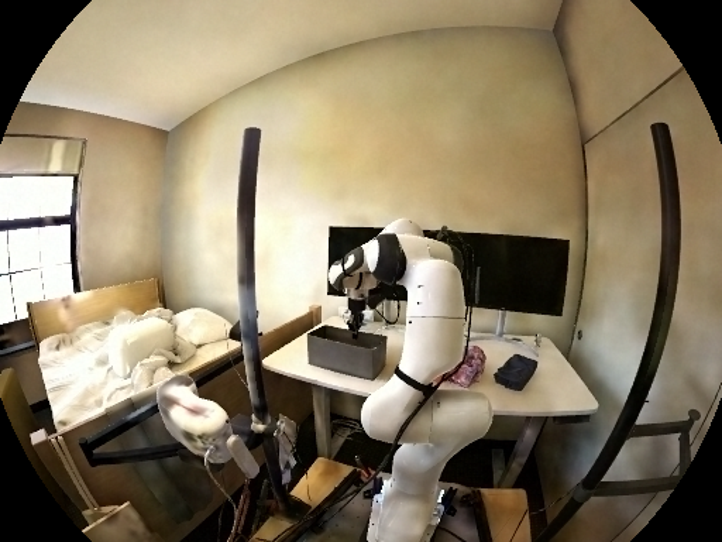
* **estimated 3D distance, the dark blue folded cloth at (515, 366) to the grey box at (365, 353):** 24.6 in
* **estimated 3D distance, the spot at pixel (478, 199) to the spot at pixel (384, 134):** 26.5 in
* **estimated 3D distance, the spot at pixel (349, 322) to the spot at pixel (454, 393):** 24.2 in
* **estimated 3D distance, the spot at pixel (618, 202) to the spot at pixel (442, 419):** 48.9 in
